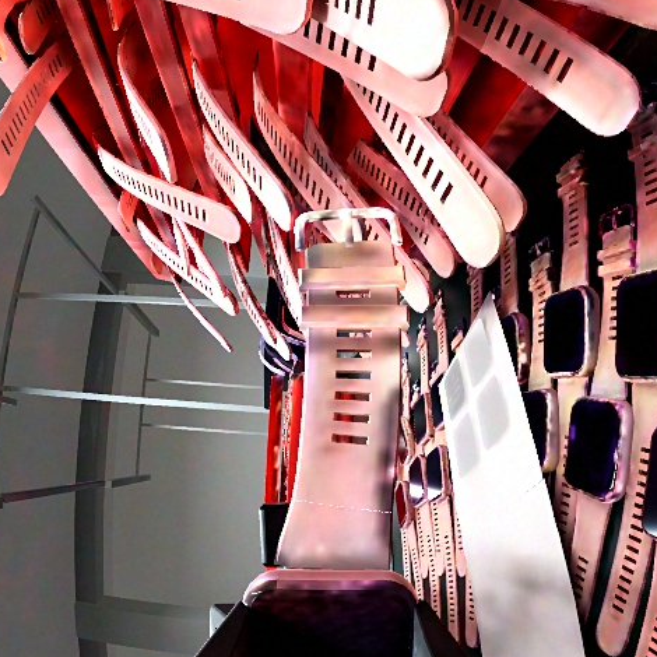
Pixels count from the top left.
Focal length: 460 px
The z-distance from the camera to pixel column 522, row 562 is 208 millimeters.
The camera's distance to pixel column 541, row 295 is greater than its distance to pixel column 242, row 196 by 58 millimeters.
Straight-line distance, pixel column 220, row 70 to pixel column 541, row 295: 202 millimeters.
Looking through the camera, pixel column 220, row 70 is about 179 millimeters away.
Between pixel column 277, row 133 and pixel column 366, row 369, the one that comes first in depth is pixel column 366, row 369.
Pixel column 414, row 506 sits 398 millimeters from the camera.
